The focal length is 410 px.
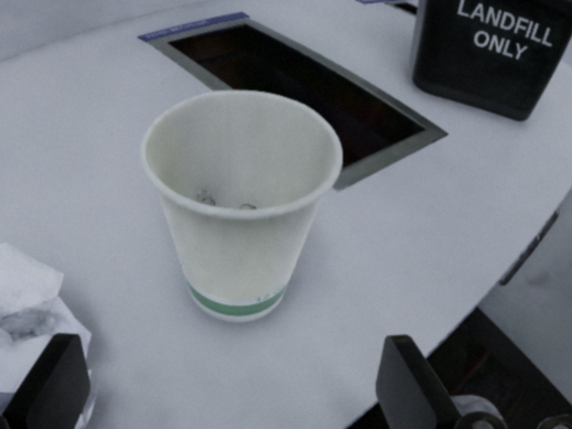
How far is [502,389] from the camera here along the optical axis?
108.0 cm

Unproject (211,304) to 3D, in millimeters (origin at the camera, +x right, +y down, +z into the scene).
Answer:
(-41, 50, 220)

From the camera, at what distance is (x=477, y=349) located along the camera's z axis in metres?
1.176

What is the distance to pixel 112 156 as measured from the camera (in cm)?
32.5

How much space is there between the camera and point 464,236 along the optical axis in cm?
30.2

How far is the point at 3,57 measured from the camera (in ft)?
1.501

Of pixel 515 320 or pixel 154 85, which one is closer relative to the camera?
pixel 154 85

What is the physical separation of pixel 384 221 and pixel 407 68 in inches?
11.43

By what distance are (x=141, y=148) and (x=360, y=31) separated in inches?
20.27

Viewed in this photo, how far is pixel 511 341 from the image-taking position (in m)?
1.090

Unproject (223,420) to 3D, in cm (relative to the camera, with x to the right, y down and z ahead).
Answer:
(-3.0, 10.5, 19.1)

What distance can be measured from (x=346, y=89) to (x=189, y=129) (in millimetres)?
303

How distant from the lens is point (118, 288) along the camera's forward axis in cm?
23.8

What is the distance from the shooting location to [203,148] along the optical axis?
0.714 feet

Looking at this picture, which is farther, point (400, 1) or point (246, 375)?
point (400, 1)

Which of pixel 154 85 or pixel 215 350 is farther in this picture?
pixel 154 85

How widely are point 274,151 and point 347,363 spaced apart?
0.409ft
